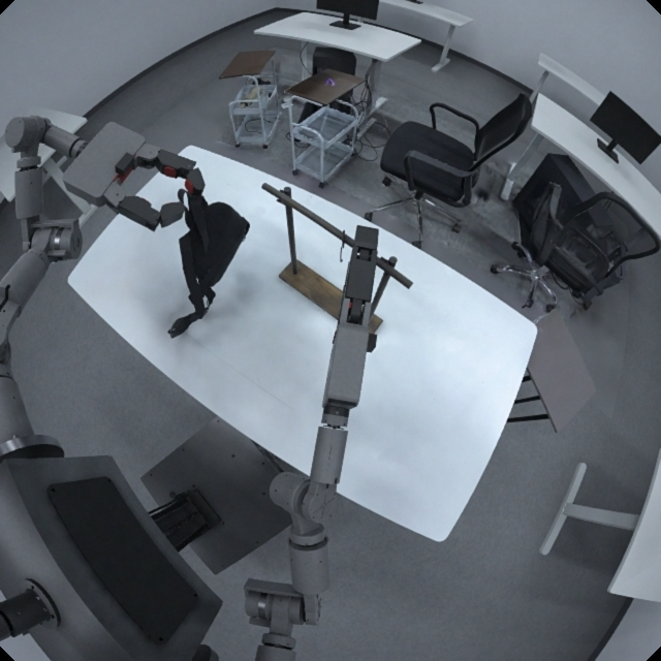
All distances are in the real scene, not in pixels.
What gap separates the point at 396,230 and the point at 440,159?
1.904 ft

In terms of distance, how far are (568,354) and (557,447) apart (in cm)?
99.1

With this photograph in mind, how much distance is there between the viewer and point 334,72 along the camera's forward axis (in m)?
1.486

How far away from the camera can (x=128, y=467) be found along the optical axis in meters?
1.419

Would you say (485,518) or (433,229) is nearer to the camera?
(485,518)

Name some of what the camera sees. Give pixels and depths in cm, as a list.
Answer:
- wooden stand (298, 279): 95.0 cm
- black backpack (217, 219): 69.3 cm
- chair (591, 225): 109.7 cm
- trolley (323, 125): 177.4 cm
- brown bar (331, 228): 58.6 cm

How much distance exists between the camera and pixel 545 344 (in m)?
1.011

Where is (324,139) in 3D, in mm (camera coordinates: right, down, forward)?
(-35, -1189, 1720)

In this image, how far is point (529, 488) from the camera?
1478 millimetres

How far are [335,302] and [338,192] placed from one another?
4.522ft

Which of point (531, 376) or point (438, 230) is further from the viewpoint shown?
point (438, 230)

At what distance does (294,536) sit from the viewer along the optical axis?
445 millimetres

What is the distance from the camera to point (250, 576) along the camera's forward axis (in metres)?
1.286

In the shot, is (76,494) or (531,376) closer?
(76,494)

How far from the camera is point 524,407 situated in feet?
5.342

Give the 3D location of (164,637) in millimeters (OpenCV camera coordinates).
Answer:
(-195, 362, 205)

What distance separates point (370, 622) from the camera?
1.219 metres

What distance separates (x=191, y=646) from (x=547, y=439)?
2.065m
